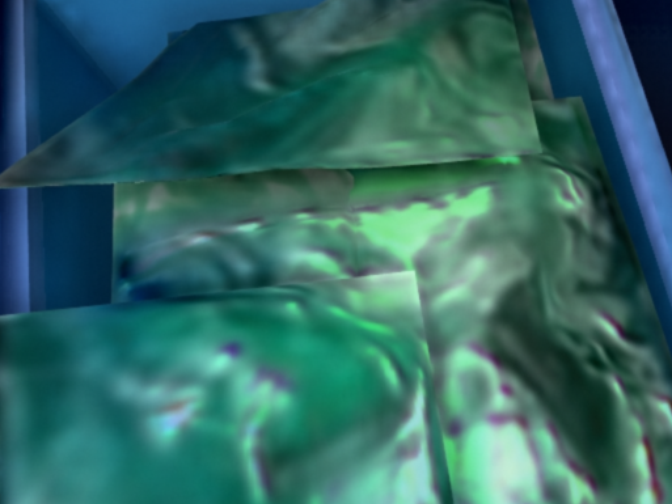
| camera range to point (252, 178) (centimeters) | 8.8 |
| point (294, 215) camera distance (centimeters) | 8.3 |
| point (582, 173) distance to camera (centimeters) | 8.8 |
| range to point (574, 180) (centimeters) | 8.5 |
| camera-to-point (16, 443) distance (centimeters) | 6.8 |
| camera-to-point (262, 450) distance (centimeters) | 6.7 |
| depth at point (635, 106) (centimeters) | 8.6 |
